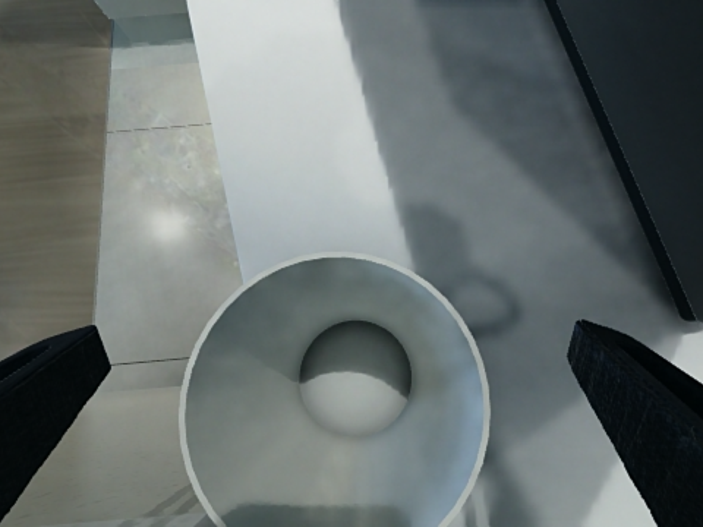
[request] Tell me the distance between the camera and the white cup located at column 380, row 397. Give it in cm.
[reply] Somewhere near 18.0 cm.
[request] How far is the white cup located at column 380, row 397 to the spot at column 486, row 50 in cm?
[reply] They're about 19.7 cm apart.
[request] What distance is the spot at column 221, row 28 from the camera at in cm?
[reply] I'd estimate 23.4 cm.
